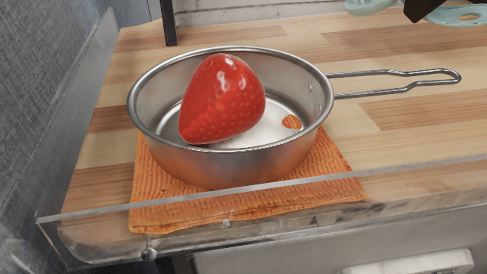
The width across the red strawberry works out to 0.04 m.
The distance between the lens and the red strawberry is 0.13 m.
